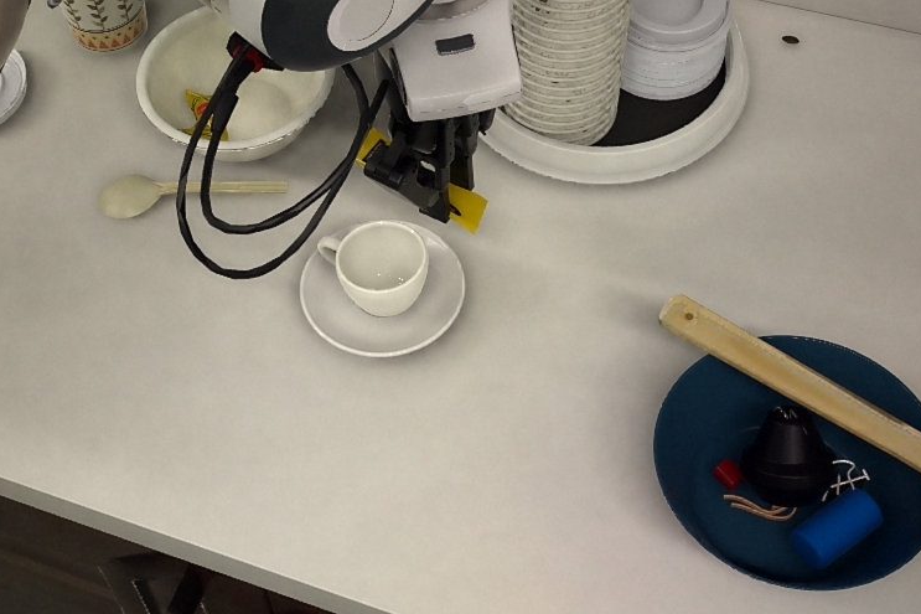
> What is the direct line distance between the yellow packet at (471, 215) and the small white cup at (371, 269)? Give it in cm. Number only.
9.8
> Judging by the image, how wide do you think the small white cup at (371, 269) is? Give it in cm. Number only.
6.6
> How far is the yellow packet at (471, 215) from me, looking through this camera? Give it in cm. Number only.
97.7
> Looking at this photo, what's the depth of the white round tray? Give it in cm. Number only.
106.8
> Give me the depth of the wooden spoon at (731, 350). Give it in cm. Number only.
91.6
